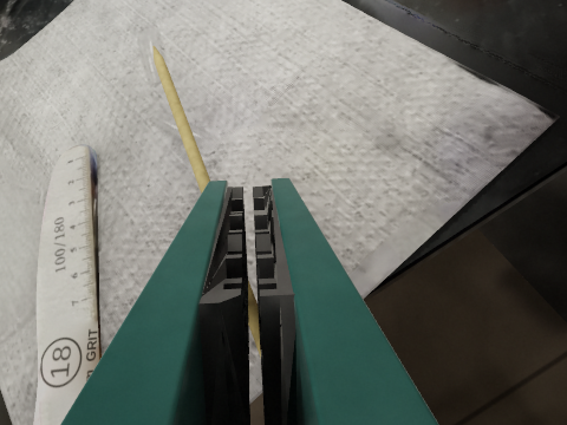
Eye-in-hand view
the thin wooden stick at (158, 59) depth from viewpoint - 0.116 m
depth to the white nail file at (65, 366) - 0.115 m
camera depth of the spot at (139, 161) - 0.143 m
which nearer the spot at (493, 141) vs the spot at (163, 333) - The spot at (163, 333)
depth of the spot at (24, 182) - 0.149 m
